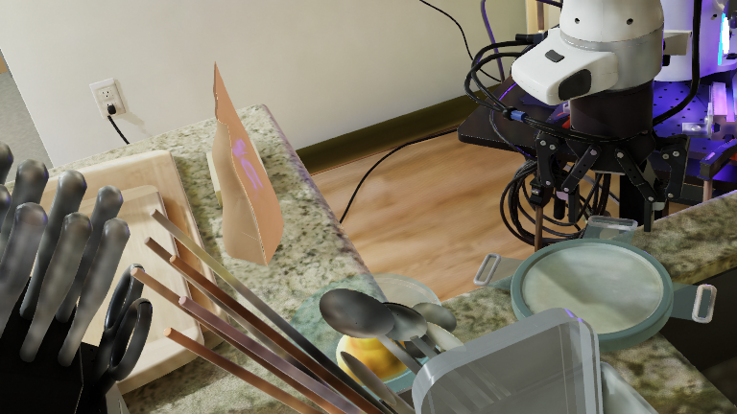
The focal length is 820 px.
**which one closer to camera, the knife at (12, 257) or the spot at pixel (499, 11)?
(A) the spot at pixel (499, 11) (B) the knife at (12, 257)**
(B) the knife at (12, 257)

**Estimate depth: the thin curved orange sheet at (254, 200).
(A) 9.7 centimetres (B) 42.4 centimetres (C) 20.2 centimetres (D) 89.0 centimetres**
(D) 89.0 centimetres

**So how far away from us is the utensil at (358, 368) in this picture?
(A) 54.7 centimetres (B) 79.6 centimetres (C) 37.6 centimetres**
(A) 54.7 centimetres

**dist the thin curved orange sheet at (254, 200) to the utensil at (358, 368)?
(A) 67.4 centimetres (B) 119.8 centimetres (C) 37.9 centimetres (D) 213.1 centimetres**
(C) 37.9 centimetres

